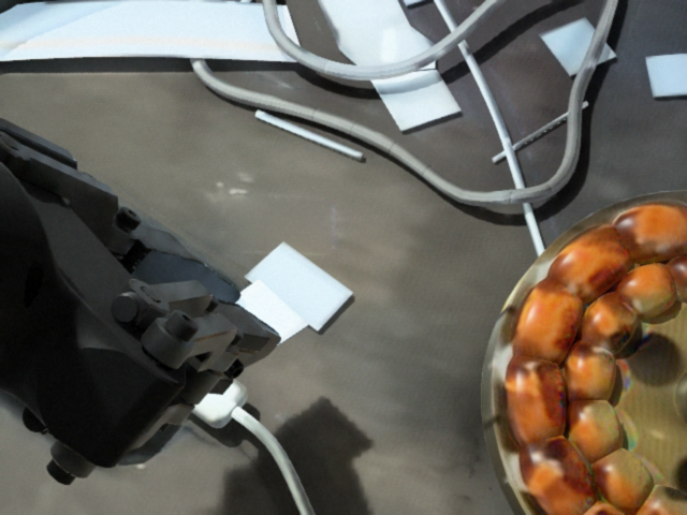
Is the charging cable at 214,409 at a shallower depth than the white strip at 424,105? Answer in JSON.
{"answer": true}
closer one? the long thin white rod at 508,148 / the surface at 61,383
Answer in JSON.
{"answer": "surface at 61,383"}
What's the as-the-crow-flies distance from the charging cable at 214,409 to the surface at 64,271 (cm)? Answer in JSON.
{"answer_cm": 14.5}
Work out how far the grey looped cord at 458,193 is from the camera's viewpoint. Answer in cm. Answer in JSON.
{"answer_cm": 50.2}
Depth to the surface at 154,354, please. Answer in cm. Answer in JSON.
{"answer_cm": 30.4}
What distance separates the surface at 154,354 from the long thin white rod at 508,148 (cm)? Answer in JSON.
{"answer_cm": 23.9}
